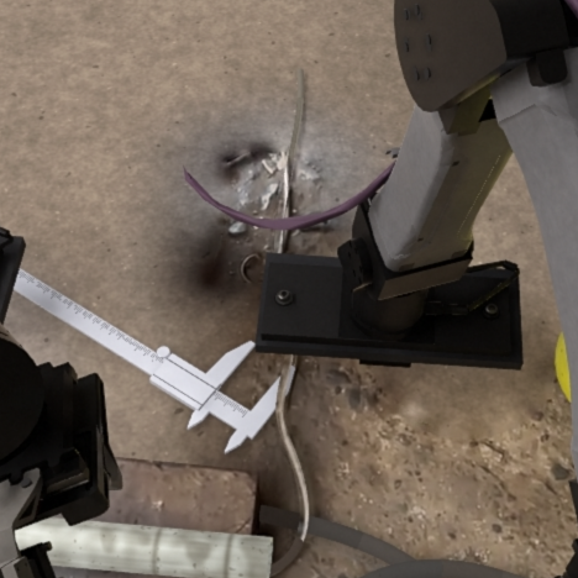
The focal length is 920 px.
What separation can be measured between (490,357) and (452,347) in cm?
3.5

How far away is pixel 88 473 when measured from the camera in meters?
0.443

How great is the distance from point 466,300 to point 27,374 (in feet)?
1.622

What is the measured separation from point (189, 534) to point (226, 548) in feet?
0.096

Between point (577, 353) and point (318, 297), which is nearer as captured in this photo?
point (577, 353)

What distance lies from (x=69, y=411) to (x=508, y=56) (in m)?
0.275

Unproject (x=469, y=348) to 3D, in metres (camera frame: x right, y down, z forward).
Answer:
(0.150, 0.050, 0.758)

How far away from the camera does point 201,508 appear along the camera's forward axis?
2.241 feet

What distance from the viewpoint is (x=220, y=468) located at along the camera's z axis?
70.1 centimetres

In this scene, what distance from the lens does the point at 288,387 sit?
81.3 centimetres

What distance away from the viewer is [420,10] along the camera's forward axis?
42.0cm

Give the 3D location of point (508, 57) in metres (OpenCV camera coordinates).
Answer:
(0.082, -0.086, 0.345)

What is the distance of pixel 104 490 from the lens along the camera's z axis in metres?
0.457

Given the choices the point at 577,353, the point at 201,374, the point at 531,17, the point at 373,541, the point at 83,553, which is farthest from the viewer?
the point at 201,374

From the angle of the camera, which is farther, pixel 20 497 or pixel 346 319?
pixel 346 319

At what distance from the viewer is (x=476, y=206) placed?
573 millimetres

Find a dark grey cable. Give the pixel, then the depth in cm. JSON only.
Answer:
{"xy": [424, 577], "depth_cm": 69.3}

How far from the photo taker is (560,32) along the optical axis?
347 millimetres

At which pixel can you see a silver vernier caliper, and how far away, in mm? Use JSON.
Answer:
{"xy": [174, 373], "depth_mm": 822}
